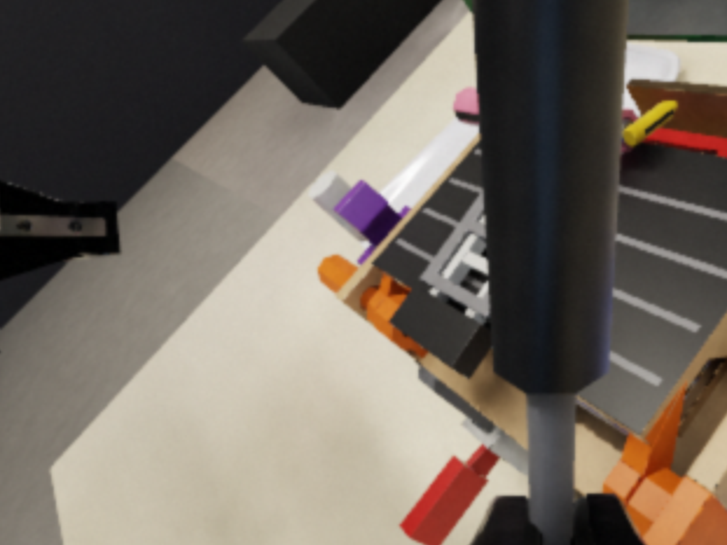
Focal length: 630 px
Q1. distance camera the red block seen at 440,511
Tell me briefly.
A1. 25.7 centimeters.

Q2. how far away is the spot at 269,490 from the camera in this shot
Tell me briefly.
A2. 45.3 centimeters or so.

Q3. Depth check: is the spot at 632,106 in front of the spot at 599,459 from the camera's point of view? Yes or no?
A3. No

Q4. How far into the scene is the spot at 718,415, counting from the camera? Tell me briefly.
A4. It's 13.8 centimeters away.

